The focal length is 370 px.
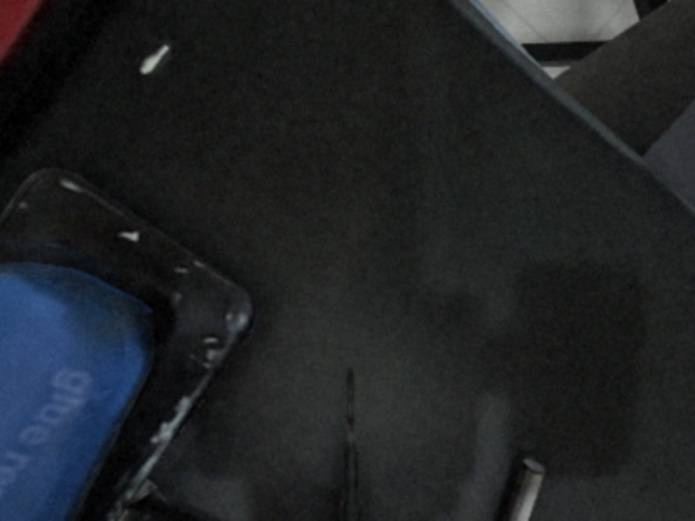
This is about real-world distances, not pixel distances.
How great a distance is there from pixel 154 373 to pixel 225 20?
0.351 ft

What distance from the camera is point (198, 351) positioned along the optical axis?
10.8cm

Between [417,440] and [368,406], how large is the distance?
20 millimetres

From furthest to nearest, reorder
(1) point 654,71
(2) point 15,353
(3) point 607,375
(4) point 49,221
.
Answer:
(1) point 654,71 → (3) point 607,375 → (4) point 49,221 → (2) point 15,353

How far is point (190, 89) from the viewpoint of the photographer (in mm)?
110

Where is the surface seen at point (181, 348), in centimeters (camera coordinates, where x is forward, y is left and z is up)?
(10.8, 5.0, -2.6)

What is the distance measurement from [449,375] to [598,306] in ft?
0.170

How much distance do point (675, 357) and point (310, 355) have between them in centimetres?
11.9

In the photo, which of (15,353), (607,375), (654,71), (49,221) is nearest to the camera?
(15,353)

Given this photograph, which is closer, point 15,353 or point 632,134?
point 15,353

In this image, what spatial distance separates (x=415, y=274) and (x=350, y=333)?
28 mm

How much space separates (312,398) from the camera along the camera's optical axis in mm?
120

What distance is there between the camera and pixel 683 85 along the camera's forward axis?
13.0cm

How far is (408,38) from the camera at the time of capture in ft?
0.365

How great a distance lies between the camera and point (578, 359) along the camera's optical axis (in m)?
0.123

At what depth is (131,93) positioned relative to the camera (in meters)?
0.109

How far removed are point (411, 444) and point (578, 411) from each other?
0.056 meters

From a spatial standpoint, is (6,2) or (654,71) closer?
(6,2)

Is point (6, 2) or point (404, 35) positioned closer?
point (6, 2)

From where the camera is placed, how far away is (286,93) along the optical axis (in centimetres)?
11.1

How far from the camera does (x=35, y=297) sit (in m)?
0.083

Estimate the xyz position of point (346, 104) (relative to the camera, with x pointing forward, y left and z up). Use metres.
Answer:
(0.112, 0.001, 0.047)

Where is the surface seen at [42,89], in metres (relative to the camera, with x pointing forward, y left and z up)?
(0.108, 0.092, 0.052)
